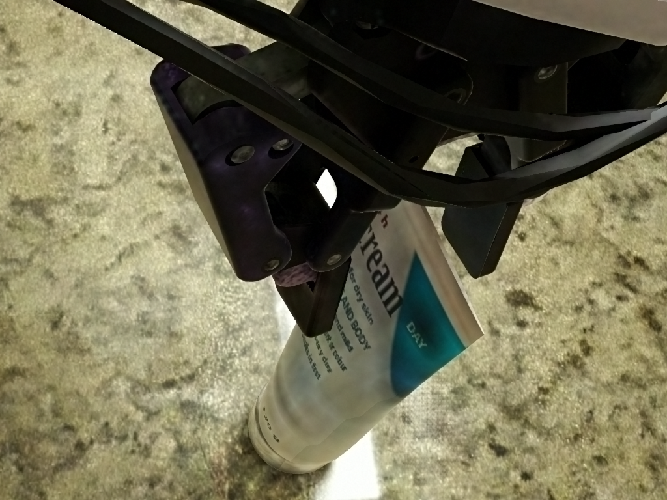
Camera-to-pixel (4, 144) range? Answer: That's 53.9 centimeters.
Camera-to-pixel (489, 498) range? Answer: That's 52.5 centimeters.
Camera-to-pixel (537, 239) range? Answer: That's 57.6 centimeters.
